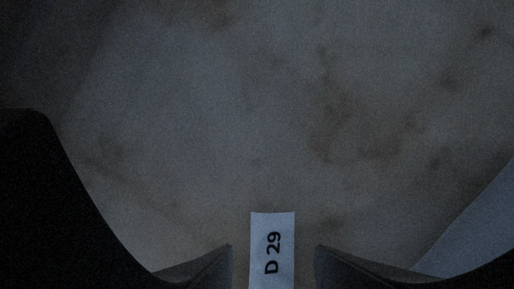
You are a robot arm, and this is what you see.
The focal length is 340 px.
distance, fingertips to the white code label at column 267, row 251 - 15 mm
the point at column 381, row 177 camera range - 143 mm
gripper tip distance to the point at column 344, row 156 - 49 mm
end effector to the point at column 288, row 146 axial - 32 mm
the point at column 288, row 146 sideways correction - 7 mm right
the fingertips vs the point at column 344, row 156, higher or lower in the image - lower
